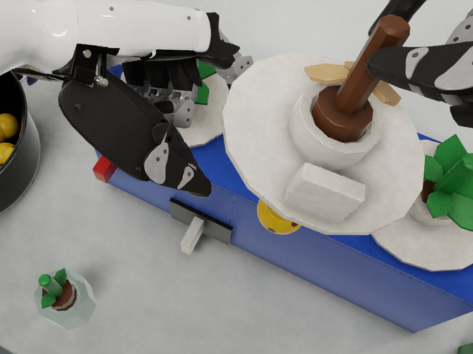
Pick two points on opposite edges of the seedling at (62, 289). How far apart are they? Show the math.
True size ≈ 2.8 cm
Endpoints: (42, 293), (74, 287)
Size in the image = √((74 - 42)² + (293 - 287)²) = 33 px
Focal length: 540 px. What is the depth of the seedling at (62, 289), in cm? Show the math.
Depth = focal length × true size / size in the image = 540 × 2.8 / 33 = 45.8 cm
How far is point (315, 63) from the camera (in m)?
0.288
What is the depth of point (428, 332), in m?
0.493
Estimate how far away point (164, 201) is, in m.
0.524
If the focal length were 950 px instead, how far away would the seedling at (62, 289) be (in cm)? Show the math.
Depth = focal length × true size / size in the image = 950 × 2.8 / 33 = 80.6 cm
